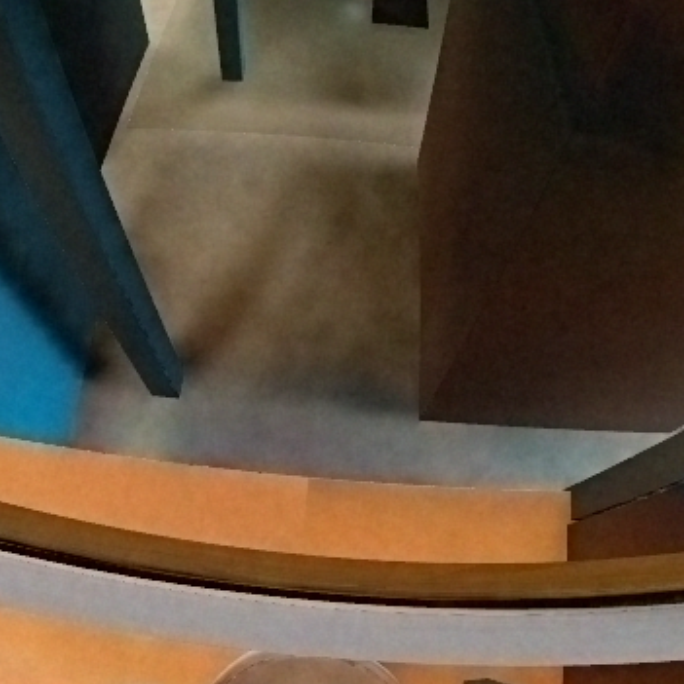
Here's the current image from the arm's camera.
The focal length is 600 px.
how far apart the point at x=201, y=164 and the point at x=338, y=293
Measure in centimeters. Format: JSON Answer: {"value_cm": 32.3}
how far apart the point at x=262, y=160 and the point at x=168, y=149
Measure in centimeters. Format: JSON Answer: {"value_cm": 16.3}
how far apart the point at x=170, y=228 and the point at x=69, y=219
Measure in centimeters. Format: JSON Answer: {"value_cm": 48.9}
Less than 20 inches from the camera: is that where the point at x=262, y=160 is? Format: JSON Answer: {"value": false}
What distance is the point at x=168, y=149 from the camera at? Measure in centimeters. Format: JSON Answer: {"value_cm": 94.6}
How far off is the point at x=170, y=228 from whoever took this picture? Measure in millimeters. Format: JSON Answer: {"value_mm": 880}
